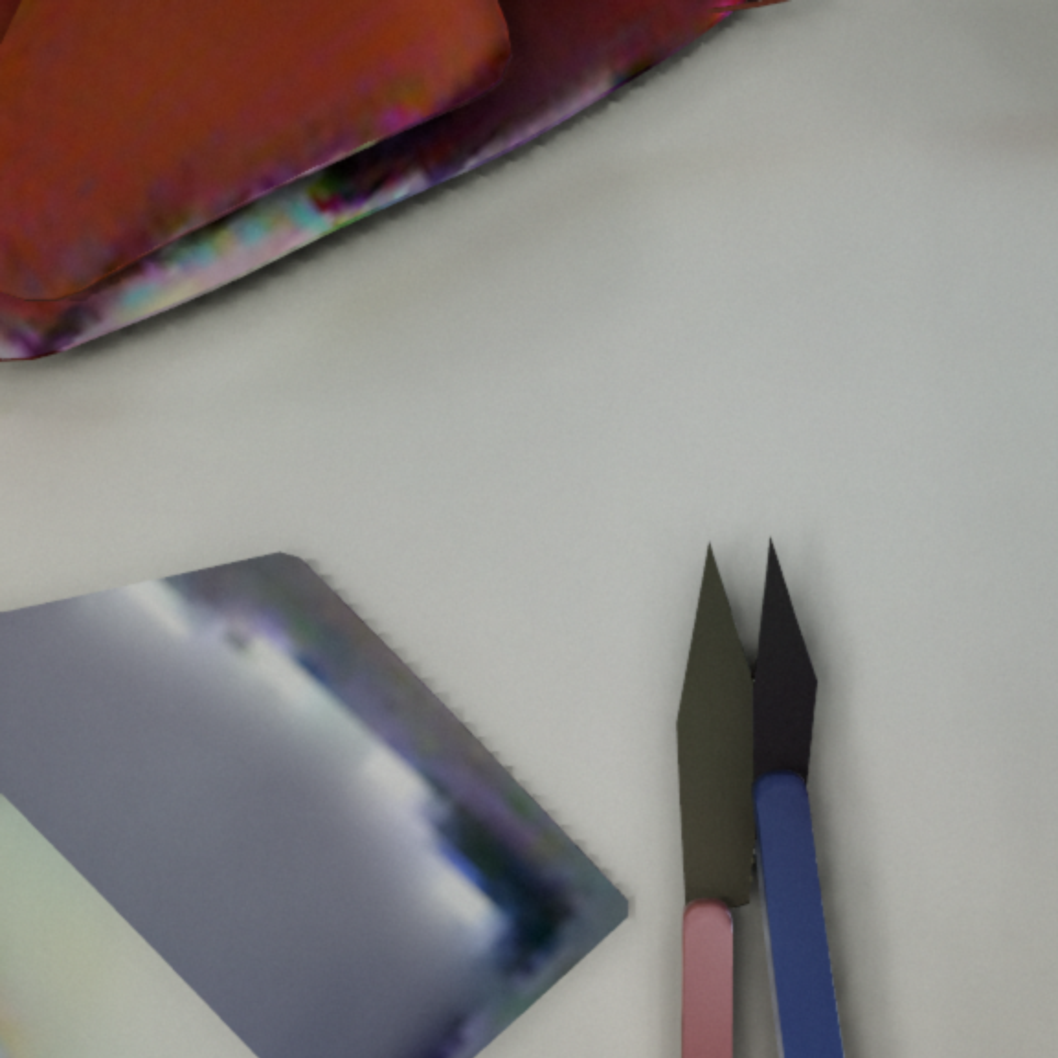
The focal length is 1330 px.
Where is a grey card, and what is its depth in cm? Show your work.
Location: (230, 783)
Edges: (76, 597), (499, 1035)
Size in pixels = sqrt((499 - 76)**2 + (1035 - 597)**2) = 609 px
Actual size ~ 8.3 cm
Distance = focal length * actual size / size in pixels = 1330 * 8.3 / 609 = 18.1 cm
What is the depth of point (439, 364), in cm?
18.4
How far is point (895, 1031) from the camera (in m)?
0.181
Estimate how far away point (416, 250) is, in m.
0.184
